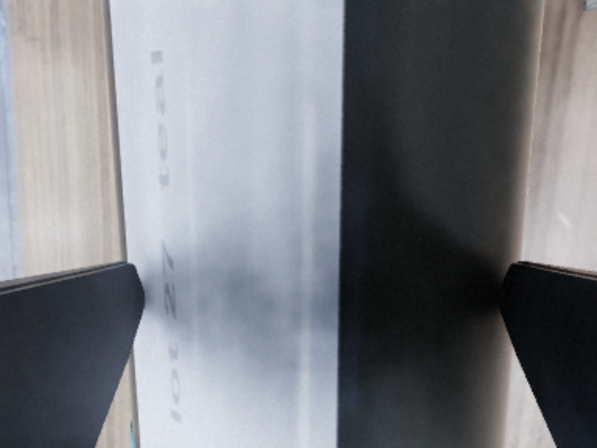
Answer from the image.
Prompt: What is the distance between the camera and the surface at (414, 400), in cm? A rough figure will do.
Response: That's 9 centimeters.

Prompt: Under 12 centimeters from the camera, the surface at (341, 87)? Write 1 for yes and 0 for no.
Response: 1

Prompt: How far is the surface at (560, 335) from me, looking through this camera, in cm? A rough figure will do.
Response: 8 centimeters or so.

Prompt: From this vantage point, how far off is the surface at (335, 232), in cm? A rough figure will do.
Response: The surface at (335, 232) sits about 8 centimeters away.

Prompt: what depth is the surface at (48, 425) at
Answer in cm. A rough figure will do.
Response: Estimated at 7 centimeters.

